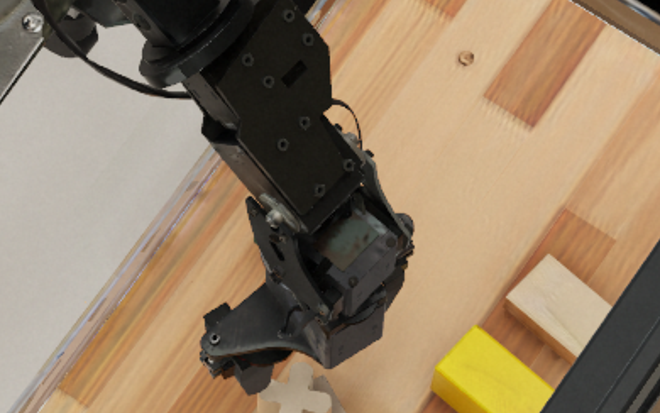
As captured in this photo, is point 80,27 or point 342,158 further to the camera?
point 80,27

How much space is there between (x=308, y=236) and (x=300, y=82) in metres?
0.075

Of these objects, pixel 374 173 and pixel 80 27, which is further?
pixel 80 27

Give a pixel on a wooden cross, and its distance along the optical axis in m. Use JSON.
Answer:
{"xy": [275, 401], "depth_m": 1.688}

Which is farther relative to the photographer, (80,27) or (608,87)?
(80,27)

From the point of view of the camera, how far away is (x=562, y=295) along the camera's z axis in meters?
1.754

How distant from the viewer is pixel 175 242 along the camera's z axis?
5.816ft

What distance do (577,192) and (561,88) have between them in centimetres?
5.1

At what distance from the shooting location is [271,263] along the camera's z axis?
5.053ft

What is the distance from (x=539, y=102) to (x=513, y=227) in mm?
63

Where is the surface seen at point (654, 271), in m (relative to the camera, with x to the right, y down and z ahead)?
(0.114, 0.023, 1.384)

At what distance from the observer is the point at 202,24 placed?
1467 millimetres

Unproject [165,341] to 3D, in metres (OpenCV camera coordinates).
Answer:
(-0.074, 0.060, 1.755)

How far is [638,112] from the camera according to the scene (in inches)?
71.03

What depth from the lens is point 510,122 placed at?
180.0cm

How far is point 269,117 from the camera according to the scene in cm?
147.9

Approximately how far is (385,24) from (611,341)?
1.532 ft

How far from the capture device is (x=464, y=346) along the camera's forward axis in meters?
1.728
